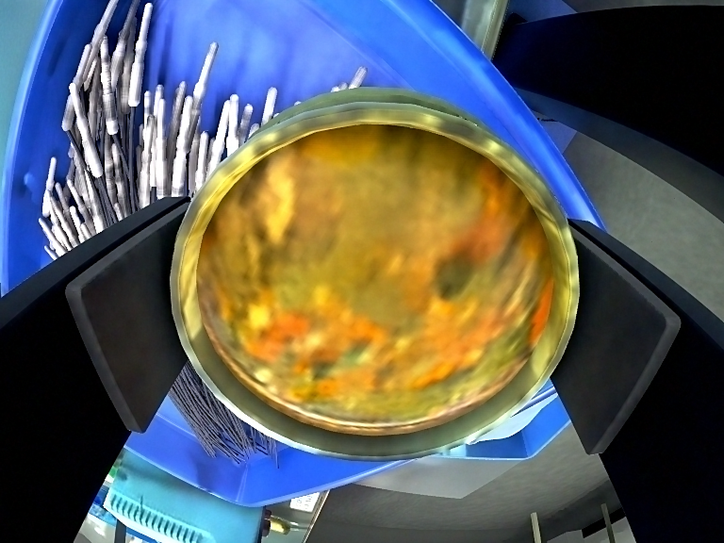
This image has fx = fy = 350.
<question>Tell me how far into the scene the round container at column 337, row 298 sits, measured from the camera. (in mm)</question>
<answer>52mm</answer>
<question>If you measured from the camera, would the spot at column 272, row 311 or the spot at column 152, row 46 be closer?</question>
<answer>The spot at column 272, row 311</answer>
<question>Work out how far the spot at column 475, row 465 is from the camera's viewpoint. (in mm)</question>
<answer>841mm</answer>
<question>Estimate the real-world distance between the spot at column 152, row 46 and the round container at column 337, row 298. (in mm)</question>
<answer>143mm</answer>
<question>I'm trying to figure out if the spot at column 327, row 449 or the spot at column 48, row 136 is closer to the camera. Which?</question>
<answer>The spot at column 327, row 449</answer>
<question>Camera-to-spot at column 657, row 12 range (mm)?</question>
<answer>199mm</answer>
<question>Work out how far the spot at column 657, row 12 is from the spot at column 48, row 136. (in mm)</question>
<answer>497mm</answer>
